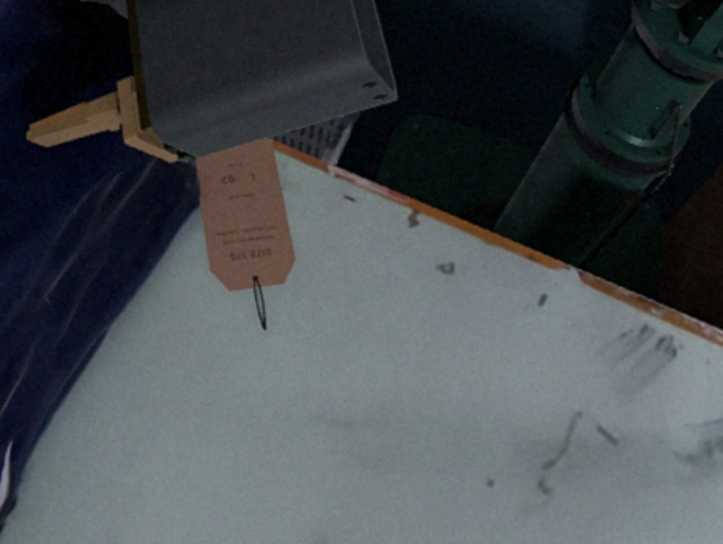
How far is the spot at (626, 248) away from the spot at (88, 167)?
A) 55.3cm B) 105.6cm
B
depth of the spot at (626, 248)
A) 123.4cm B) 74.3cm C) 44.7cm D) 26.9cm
A
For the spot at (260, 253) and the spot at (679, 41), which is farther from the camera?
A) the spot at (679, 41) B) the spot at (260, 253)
A
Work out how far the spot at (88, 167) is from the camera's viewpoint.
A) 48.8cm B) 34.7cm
B
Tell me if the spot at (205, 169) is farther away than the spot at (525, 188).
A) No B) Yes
A
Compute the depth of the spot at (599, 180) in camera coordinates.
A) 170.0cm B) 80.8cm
B
